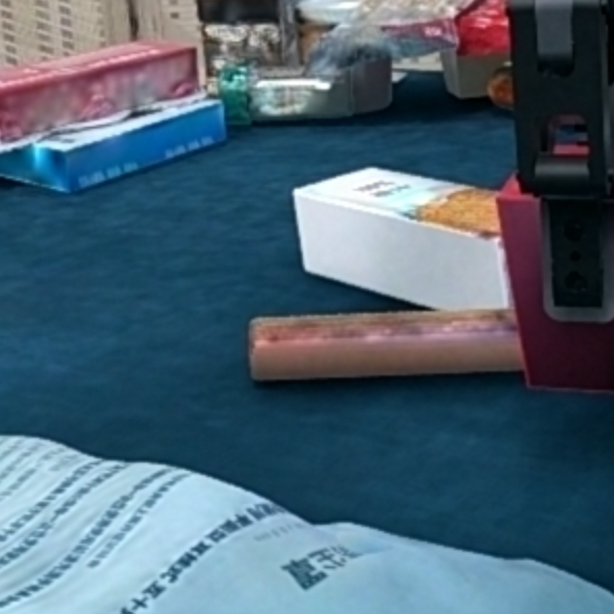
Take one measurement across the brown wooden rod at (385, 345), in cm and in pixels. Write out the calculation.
Real size ≈ 2.3 cm
Edge pixels: (384, 313), (387, 375)
Size in the image = √((387 - 384)² + (375 - 313)²) = 62 px
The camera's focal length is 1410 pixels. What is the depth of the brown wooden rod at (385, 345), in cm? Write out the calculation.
Distance from the camera = focal length × real size / size in the image = 1410 × 2.3 / 62 = 52.3 cm
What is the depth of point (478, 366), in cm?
53.4
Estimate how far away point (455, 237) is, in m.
0.59
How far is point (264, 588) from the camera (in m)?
0.34
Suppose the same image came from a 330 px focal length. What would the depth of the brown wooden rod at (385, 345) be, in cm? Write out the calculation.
Distance from the camera = focal length × real size / size in the image = 330 × 2.3 / 62 = 12.2 cm
